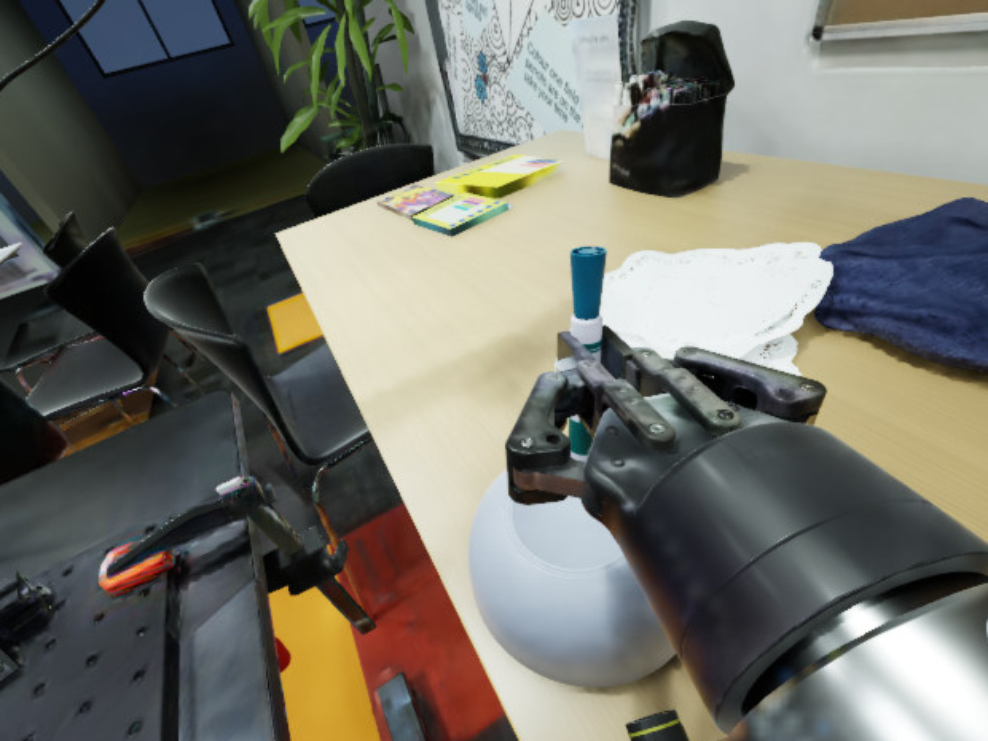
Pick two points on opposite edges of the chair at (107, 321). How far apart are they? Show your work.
Real size: about 50.9 cm
Edge pixels: (101, 404), (115, 229)
Size in the image = sqrt((115 - 101)^2 + (404 - 229)^2) = 176 px
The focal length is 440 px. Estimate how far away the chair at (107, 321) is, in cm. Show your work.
Depth = focal length * real size / size in the image = 440 * 50.9 / 176 = 127.2 cm
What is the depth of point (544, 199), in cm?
93.2
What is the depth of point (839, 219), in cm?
63.4
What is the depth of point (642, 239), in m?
0.707
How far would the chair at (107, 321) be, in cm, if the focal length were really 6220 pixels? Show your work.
Depth = focal length * real size / size in the image = 6220 * 50.9 / 176 = 1798.9 cm
